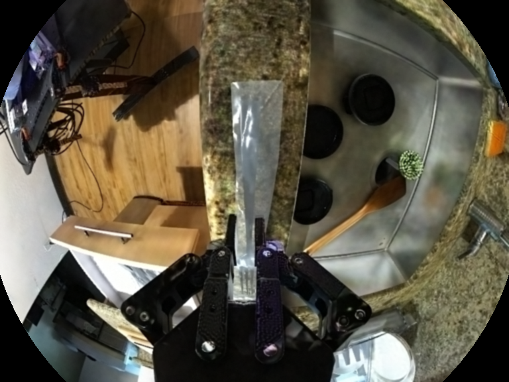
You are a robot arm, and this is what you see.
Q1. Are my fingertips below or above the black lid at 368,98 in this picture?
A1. below

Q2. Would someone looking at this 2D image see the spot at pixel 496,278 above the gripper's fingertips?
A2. no

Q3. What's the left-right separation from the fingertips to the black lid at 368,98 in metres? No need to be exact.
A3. 0.21 m right

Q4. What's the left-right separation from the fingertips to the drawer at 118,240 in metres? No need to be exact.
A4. 0.31 m left

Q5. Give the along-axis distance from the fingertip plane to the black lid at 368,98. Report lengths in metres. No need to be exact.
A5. roughly 0.19 m

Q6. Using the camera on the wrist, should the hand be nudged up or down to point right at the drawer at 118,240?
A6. down

